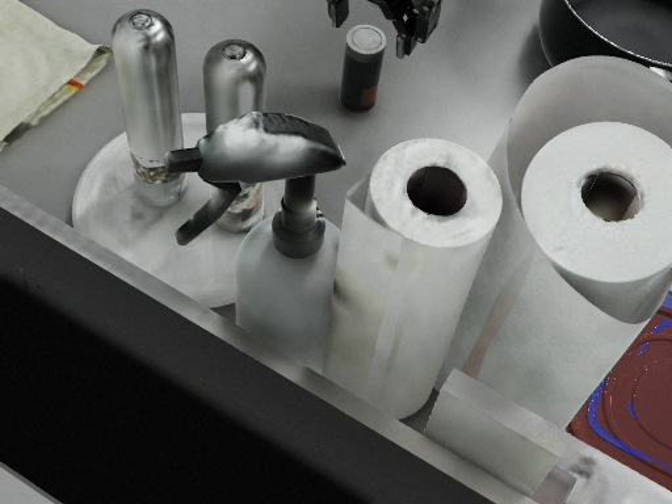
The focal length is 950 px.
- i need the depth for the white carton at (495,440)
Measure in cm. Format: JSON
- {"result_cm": 66.0}
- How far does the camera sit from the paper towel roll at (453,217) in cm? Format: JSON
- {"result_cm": 60.6}
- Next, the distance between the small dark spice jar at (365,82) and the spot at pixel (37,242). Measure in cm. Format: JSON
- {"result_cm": 36.6}
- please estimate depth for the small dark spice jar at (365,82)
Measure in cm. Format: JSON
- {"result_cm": 97.0}
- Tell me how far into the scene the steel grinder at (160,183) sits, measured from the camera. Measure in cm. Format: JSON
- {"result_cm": 89.5}
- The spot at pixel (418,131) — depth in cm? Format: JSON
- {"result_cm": 100.6}
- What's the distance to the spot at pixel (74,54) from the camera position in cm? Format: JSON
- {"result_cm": 100.7}
